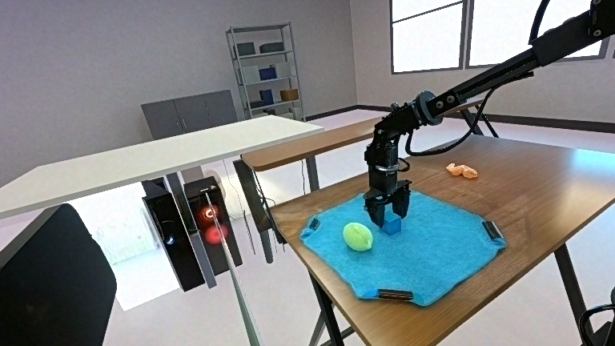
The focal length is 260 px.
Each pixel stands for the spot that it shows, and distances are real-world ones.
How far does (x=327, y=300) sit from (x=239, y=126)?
152.3 centimetres

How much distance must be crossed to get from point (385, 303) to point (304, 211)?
28.8 cm

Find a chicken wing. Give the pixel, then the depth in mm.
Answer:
[468,171], 614 mm

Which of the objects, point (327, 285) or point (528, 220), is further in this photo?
point (528, 220)

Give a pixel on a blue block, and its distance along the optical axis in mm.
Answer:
(395, 227), 461 mm

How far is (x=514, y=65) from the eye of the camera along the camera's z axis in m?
0.265

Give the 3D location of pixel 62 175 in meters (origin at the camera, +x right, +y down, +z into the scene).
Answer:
(-1.196, 0.010, 1.258)

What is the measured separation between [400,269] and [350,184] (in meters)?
0.322

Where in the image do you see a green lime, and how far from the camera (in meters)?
(355, 240), 0.418 meters

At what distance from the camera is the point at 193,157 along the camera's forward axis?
1200 millimetres

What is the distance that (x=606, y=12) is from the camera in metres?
0.183

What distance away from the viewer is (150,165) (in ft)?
3.867

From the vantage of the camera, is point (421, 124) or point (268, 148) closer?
point (421, 124)

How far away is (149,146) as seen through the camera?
5.241ft

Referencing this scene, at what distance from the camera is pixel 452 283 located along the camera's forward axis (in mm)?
350

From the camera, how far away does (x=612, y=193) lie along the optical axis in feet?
1.596

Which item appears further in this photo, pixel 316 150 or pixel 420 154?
pixel 316 150

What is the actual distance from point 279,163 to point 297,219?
0.128 meters

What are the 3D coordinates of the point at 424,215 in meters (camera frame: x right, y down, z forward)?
(0.229, 0.084, 0.504)

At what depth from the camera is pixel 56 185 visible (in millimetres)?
1101
